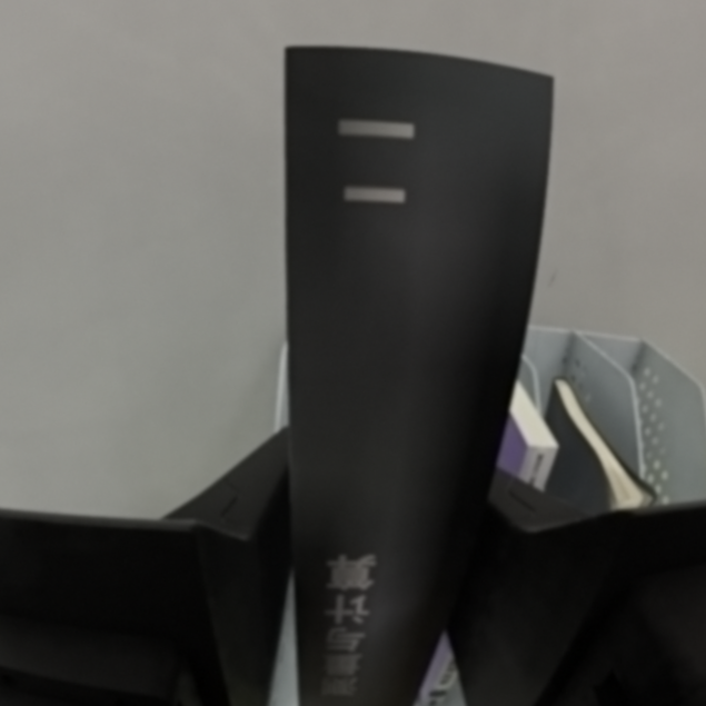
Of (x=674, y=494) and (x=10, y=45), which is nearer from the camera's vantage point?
(x=10, y=45)

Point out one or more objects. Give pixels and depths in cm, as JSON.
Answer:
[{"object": "black book", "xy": [390, 184], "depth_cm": 4.0}]

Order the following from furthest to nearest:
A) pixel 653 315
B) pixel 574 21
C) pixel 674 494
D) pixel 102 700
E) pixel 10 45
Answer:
pixel 653 315 > pixel 574 21 > pixel 674 494 > pixel 10 45 > pixel 102 700

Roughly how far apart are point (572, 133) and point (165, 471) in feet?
1.755

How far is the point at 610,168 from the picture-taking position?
0.440 metres

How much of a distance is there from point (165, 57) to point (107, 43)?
0.049 metres

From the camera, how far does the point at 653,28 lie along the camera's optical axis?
38.4cm

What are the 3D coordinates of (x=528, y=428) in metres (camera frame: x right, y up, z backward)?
(0.079, -0.032, -0.200)

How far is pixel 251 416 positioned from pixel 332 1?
0.380 meters

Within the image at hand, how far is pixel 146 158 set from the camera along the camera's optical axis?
0.326 m

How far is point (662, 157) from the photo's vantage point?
1.482 feet

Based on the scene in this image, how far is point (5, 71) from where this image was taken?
0.258 metres

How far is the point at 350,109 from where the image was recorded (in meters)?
0.037

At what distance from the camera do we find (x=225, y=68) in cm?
31.6

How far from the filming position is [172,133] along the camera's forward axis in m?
0.325

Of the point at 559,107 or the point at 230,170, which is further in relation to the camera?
the point at 559,107

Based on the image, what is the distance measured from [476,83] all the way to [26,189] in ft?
1.293

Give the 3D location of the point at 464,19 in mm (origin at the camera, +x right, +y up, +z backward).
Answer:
(103, 299, -345)
